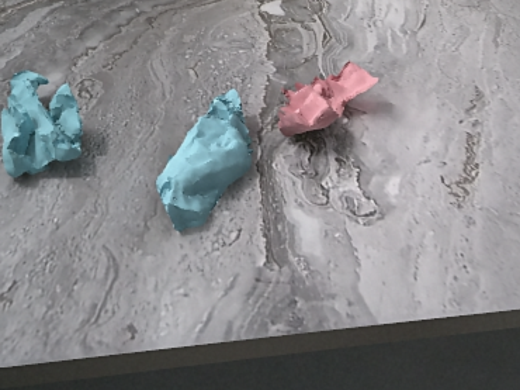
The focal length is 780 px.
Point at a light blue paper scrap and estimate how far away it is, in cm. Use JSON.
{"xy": [205, 154], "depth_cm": 41.9}
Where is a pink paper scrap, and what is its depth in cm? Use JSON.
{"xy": [312, 102], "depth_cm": 46.6}
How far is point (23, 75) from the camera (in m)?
0.456
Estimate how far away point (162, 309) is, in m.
0.368
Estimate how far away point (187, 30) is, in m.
0.540
